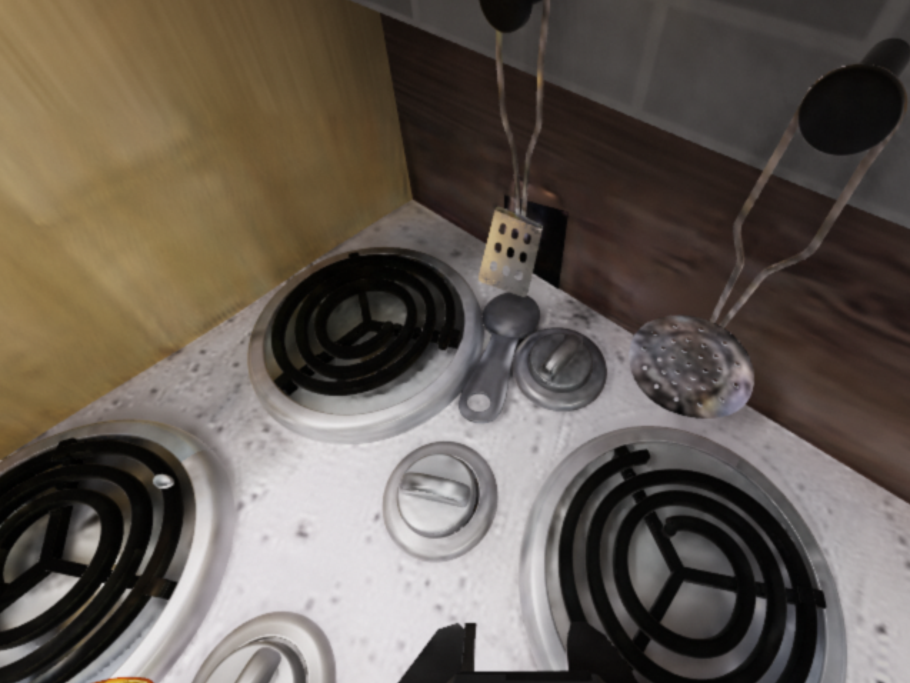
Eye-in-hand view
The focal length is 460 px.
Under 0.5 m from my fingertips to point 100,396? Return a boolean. true
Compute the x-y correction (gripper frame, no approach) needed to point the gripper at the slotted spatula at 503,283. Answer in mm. left by 7 mm, up by 124 mm
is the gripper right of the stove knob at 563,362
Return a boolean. false
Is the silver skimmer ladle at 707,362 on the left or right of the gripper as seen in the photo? right
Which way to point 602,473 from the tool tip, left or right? right
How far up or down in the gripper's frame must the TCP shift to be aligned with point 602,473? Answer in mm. up by 35 mm
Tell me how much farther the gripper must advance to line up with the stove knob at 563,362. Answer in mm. about 102 mm
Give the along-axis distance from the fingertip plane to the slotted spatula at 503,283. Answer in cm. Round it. about 7 cm
